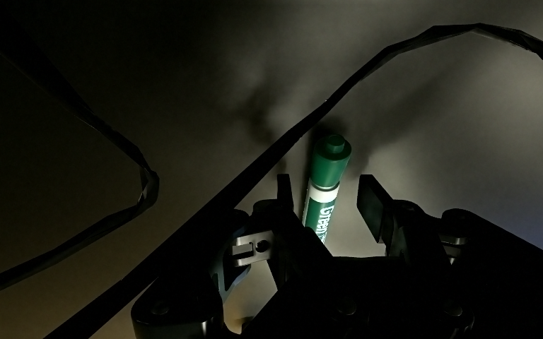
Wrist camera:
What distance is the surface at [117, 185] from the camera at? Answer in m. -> 0.183
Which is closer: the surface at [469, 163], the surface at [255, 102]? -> surface at [255, 102]
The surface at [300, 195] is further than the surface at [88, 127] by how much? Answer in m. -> 0.047
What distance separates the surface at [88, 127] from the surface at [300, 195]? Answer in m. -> 0.125
